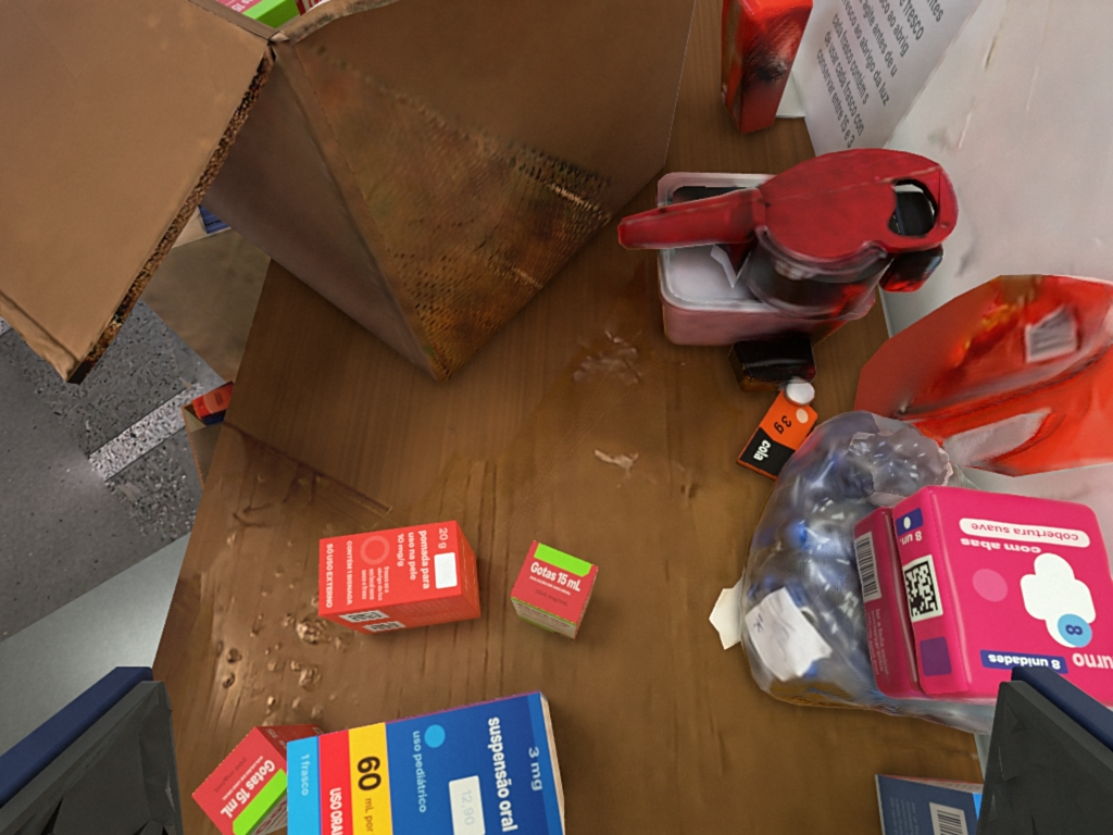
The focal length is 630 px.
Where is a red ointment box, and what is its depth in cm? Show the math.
Position in the image: (373, 575)
Opposite edges: (319, 584), (468, 563)
Span in the image = √((468 - 319)² + (584 - 563)²) = 150 px
Actual span ≈ 8.1 cm
Distance from the camera = focal length × actual span / span in the image = 630 × 8.1 / 150 = 34.0 cm
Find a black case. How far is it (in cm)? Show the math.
Position in the image: (772, 354)
Opposite edges: (731, 367), (815, 362)
Span in the image = √((815 - 731)² + (367 - 362)²) = 84 px
Actual span ≈ 6.1 cm
Distance from the camera = focal length × actual span / span in the image = 630 × 6.1 / 84 = 45.8 cm
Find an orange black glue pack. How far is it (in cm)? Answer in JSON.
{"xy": [773, 450], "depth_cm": 46.2}
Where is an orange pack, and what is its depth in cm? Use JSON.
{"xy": [1014, 350], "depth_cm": 33.2}
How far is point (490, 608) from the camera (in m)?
0.42
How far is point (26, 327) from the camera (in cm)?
26.8
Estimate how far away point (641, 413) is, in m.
0.49
